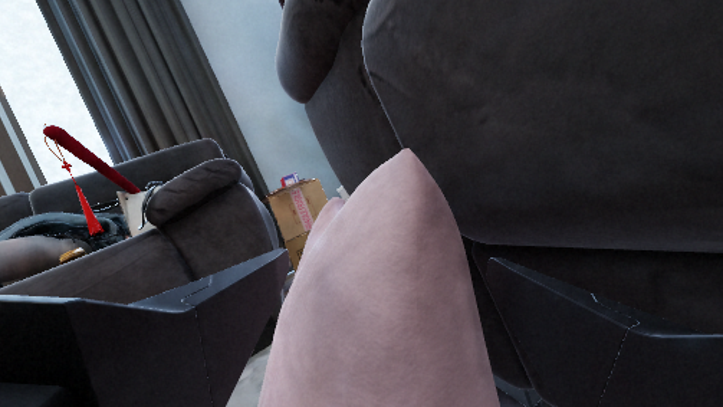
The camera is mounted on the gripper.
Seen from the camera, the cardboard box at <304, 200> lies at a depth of 1005mm.
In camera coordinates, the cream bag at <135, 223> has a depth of 773mm.
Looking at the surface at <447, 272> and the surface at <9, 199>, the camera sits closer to the surface at <447, 272>.
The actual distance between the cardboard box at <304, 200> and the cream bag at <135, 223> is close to 538mm.
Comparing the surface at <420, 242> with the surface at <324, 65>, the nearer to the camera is the surface at <420, 242>.
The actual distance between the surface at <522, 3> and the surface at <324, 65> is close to 212mm.
